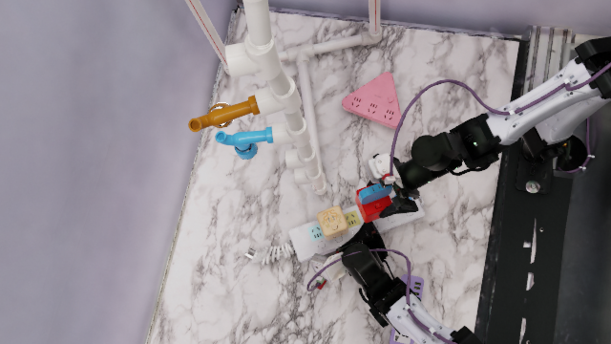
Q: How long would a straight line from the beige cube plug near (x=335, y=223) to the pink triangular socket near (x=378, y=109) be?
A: It comes to 0.31 m.
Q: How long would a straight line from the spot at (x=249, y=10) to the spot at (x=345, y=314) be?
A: It comes to 0.87 m.
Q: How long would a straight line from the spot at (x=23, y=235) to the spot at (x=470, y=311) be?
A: It comes to 0.91 m.
